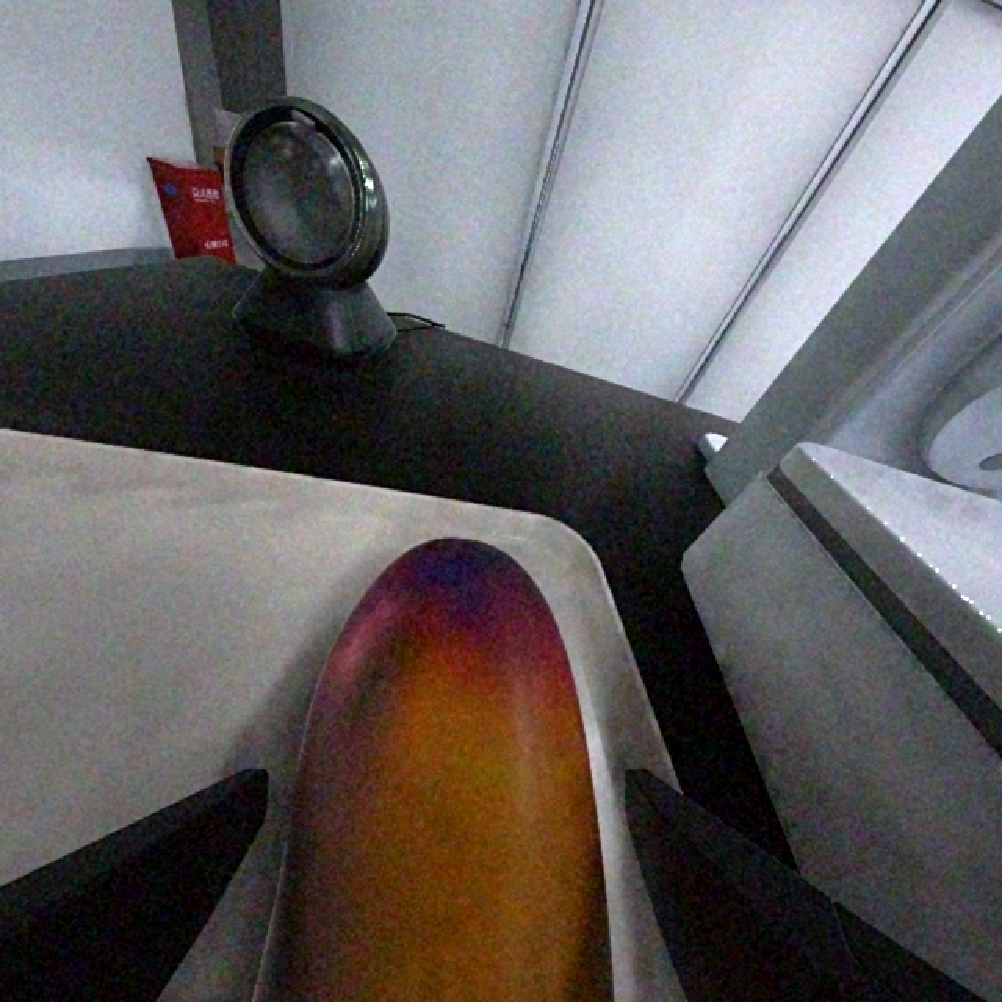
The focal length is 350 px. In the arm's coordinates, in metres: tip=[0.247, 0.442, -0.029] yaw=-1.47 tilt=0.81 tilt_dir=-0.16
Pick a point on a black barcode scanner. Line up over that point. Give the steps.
Black barcode scanner: pixel (312, 169)
Going straight down, the gripper lands at: (424, 823)
Gap right in the image ≈ -0.127 m
Gap up in the image ≈ 0.276 m
Image right, in the arm's axes = (cos(yaw), sin(yaw)) = (cos(-1.47), sin(-1.47)) = (0.101, -0.995)
Image up, in the arm's axes = (-sin(yaw), cos(yaw)) = (0.995, 0.101)
Move = gap right · image right + gap up · image up = -0.127 · (0.101, -0.995) + 0.276 · (0.995, 0.101) = (0.262, 0.154) m
Target = tip + move = (0.247, 0.442) + (0.262, 0.154) = (0.509, 0.596) m
Distance to move = √(0.262² + 0.154²) = 0.304 m
Lined up to begin with (within 0.02 m)? 0.304 ≥ 0.02, so no
